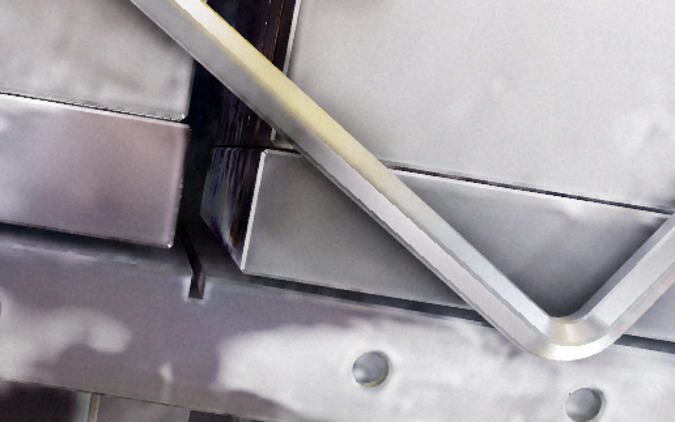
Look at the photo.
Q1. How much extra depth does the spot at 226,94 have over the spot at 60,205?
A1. 0.127m.

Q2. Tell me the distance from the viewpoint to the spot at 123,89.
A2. 0.163m.

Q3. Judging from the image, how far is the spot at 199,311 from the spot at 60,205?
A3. 0.035m.

